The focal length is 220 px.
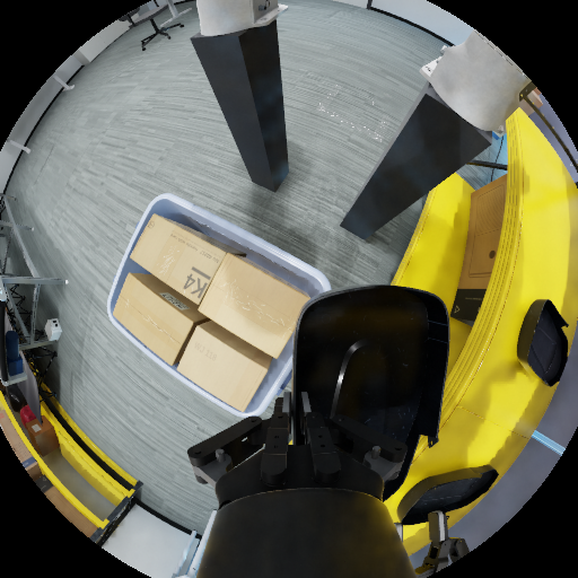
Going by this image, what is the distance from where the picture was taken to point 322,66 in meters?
1.029

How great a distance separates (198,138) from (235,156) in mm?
325

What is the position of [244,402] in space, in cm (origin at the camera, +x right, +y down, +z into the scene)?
(-11.5, 29.2, 50.8)

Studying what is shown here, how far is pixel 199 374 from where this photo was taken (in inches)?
20.23

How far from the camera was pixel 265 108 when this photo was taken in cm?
48.7

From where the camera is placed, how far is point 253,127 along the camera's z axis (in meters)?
0.545

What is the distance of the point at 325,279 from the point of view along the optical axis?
51.0 centimetres

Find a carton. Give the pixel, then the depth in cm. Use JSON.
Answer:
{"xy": [243, 306], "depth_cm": 51.0}

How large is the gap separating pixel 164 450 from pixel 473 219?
7.458 ft

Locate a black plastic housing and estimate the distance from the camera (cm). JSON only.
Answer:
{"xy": [530, 333], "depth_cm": 22.1}

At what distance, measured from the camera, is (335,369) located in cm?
19.2

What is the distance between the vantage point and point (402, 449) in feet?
0.294

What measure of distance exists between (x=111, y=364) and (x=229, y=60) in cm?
166.1

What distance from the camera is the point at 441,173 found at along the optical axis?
347 millimetres

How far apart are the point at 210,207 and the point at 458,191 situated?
1.270 meters

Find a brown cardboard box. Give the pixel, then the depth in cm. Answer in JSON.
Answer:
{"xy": [196, 270], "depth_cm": 51.9}

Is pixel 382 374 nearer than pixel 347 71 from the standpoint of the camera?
Yes

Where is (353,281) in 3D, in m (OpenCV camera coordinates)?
(0.311, -0.035, 1.023)

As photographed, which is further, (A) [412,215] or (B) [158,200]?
(A) [412,215]

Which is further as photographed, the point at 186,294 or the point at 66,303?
the point at 66,303
